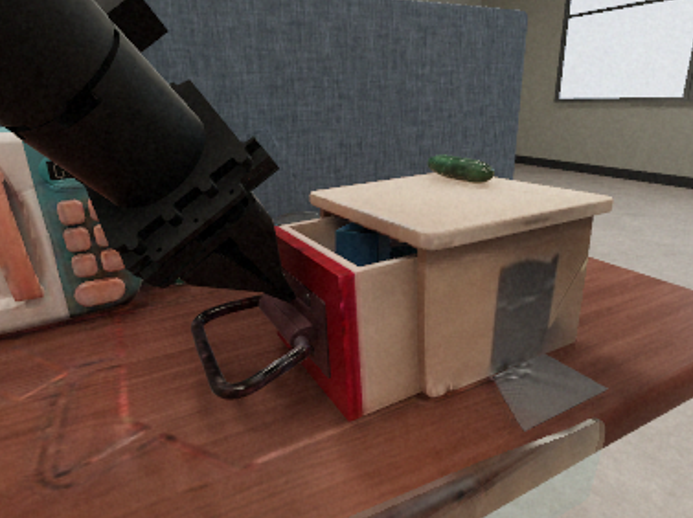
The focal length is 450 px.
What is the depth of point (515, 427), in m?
0.243
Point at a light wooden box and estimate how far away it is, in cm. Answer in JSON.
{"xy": [491, 287], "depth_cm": 26.2}
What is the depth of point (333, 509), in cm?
19.7
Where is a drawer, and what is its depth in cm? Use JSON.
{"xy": [350, 302], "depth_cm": 22.6}
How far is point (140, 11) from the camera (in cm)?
23.6
